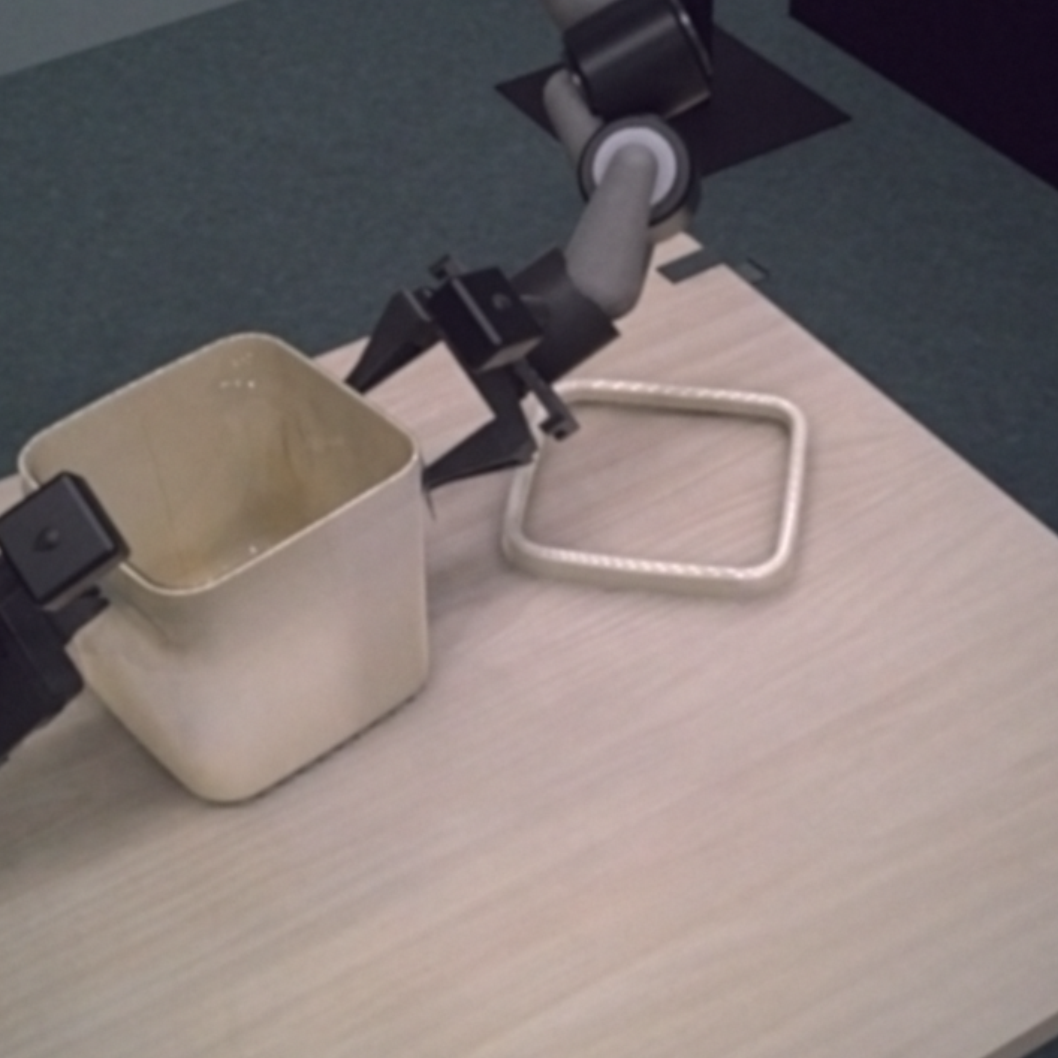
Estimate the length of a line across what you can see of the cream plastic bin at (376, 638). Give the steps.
Real span ≈ 15.3 cm
Edge pixels: (136, 735), (426, 639)
Apparent span = √((426 − 136)² + (735 − 639)²) = 305 px
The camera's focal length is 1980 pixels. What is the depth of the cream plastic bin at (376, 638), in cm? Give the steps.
Distance = focal length × real span ÷ apparent span = 1980 × 15.3 ÷ 305 = 99.3 cm
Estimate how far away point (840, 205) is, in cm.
241.8
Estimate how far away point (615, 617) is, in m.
1.059
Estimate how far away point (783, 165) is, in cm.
249.1
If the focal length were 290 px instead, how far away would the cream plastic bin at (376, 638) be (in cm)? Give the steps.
Distance = focal length × real span ÷ apparent span = 290 × 15.3 ÷ 305 = 14.5 cm
